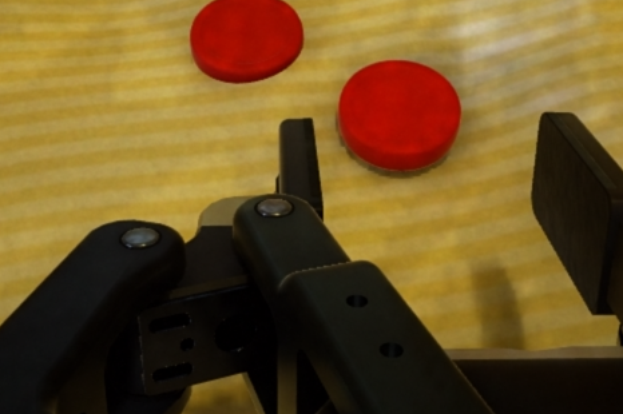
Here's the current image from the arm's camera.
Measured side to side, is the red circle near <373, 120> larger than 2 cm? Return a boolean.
true
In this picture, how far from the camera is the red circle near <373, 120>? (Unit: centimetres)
22.6 cm
